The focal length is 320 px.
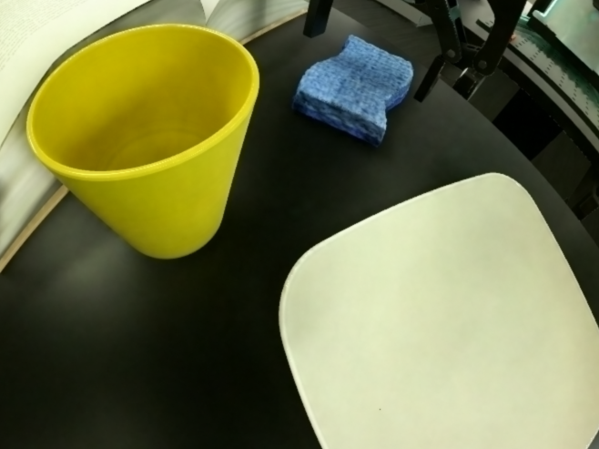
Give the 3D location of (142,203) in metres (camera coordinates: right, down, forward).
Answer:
(-0.044, -0.006, 0.083)

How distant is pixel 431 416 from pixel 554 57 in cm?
56.1

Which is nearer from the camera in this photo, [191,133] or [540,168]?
[191,133]

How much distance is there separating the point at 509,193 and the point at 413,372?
0.14 metres

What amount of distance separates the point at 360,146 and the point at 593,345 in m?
0.23

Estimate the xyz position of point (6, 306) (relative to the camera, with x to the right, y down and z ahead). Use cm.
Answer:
(-15.1, 4.1, 11.4)

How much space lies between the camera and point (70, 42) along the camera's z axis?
10.6cm

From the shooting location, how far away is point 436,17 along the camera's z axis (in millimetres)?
142

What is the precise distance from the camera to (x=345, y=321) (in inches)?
5.41

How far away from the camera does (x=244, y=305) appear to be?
142 mm

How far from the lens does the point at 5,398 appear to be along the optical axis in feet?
0.30

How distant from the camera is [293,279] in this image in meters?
0.13

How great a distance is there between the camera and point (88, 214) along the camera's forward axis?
147 millimetres

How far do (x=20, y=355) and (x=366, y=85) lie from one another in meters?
0.26

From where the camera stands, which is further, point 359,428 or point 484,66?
point 484,66

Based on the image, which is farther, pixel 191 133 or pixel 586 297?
pixel 586 297

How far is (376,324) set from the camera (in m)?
0.14
